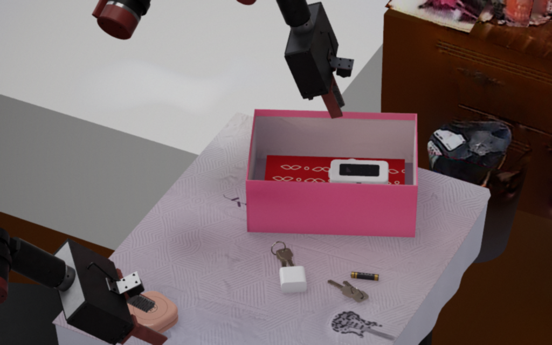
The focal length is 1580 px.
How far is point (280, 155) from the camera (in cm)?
273.0
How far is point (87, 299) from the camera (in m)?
2.154
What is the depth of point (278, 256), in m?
2.537
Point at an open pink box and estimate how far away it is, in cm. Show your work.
Position in the image: (315, 135)
Edge pixels: (246, 170), (417, 175)
Size in pixels = sqrt((417 - 246)**2 + (175 - 170)**2) = 171 px
Real size ~ 29.8 cm
Depth = focal length * real size / size in pixels = 1580 * 29.8 / 171 = 275.3 cm
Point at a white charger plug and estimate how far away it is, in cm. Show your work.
Position in the image: (292, 280)
Edge pixels: (292, 266), (294, 292)
Size in pixels = sqrt((294 - 292)**2 + (292 - 266)**2) = 26 px
Real size ~ 4.2 cm
Depth = focal length * real size / size in pixels = 1580 * 4.2 / 26 = 255.2 cm
